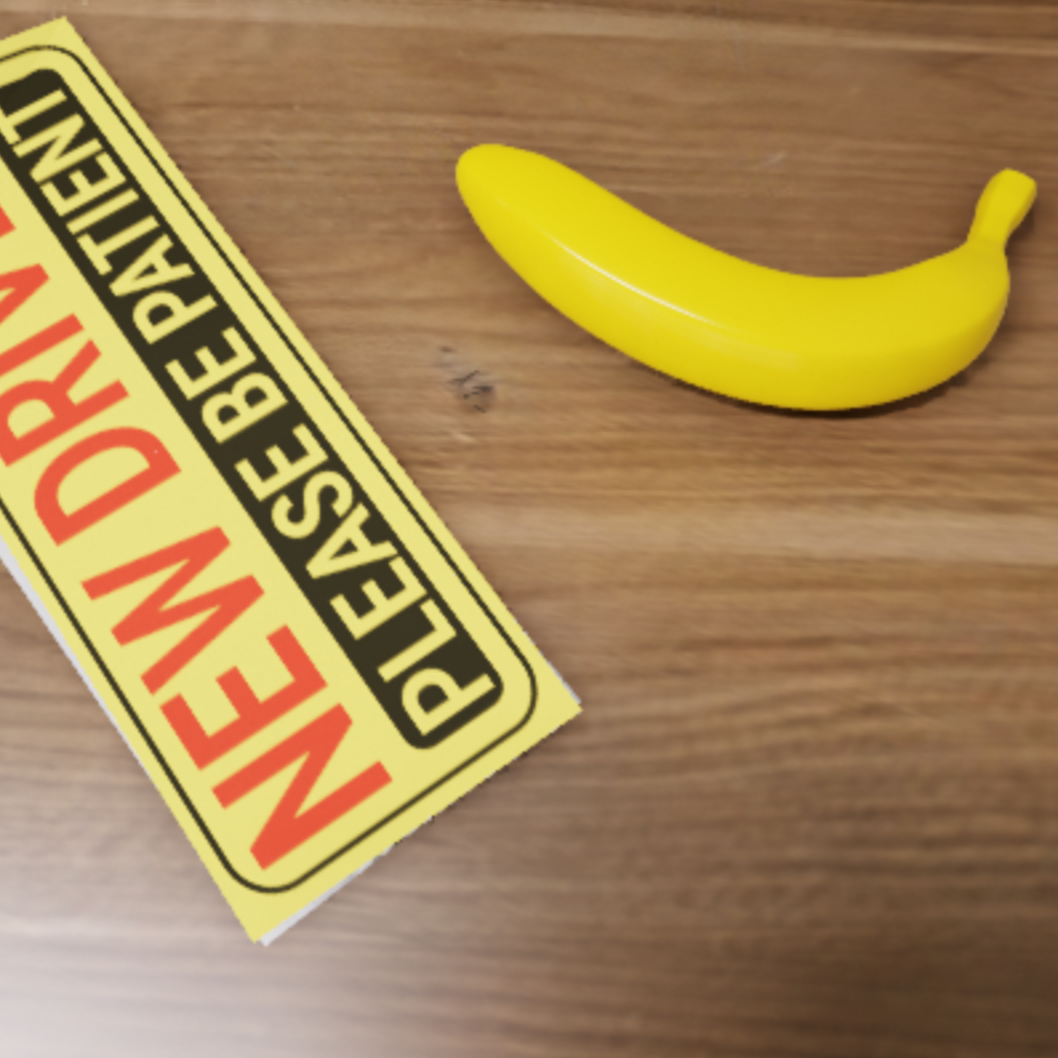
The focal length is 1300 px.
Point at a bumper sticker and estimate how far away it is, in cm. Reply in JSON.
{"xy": [54, 262], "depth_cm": 38.0}
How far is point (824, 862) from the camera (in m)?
0.327
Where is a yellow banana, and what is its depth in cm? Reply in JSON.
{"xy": [747, 315], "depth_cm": 34.3}
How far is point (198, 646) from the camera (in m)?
0.340
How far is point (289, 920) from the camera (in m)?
0.318
